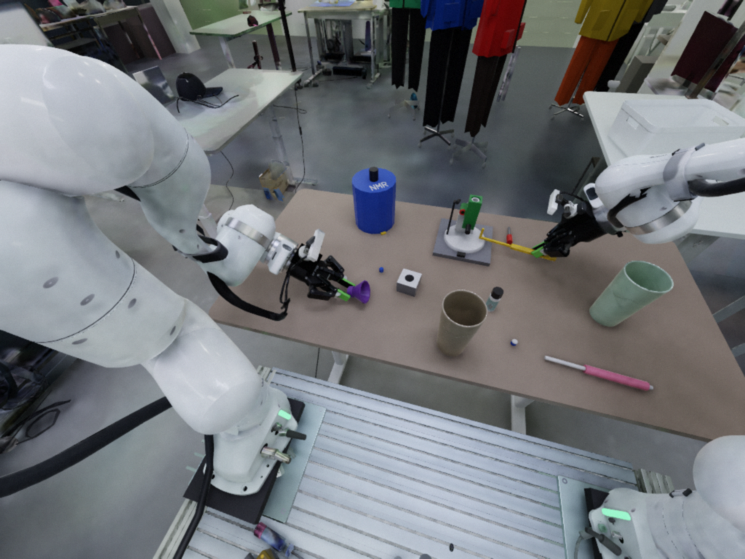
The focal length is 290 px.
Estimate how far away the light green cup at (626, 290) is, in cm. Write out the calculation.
Real size: about 9.2 cm
Opposite edges: (616, 275), (639, 309)
Apparent size = sqrt((639 - 616)^2 + (309 - 275)^2) = 41 px
Distance = focal length * real size / apparent size = 290 * 9.2 / 41 = 65.1 cm
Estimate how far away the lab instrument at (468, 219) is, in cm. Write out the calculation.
Real size: about 19.1 cm
Opposite edges: (460, 261), (473, 195)
Apparent size = sqrt((473 - 460)^2 + (261 - 195)^2) = 67 px
Distance = focal length * real size / apparent size = 290 * 19.1 / 67 = 82.7 cm
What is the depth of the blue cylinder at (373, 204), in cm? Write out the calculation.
Real size: about 20.7 cm
Opposite edges: (373, 166), (373, 233)
Apparent size = 233 - 166 = 67 px
Distance = focal length * real size / apparent size = 290 * 20.7 / 67 = 89.6 cm
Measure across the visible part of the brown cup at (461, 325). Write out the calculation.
Real size: about 8.4 cm
Opposite edges: (440, 310), (474, 334)
Apparent size = sqrt((474 - 440)^2 + (334 - 310)^2) = 42 px
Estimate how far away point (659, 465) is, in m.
1.271
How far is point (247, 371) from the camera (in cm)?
41.0
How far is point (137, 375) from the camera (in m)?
1.597
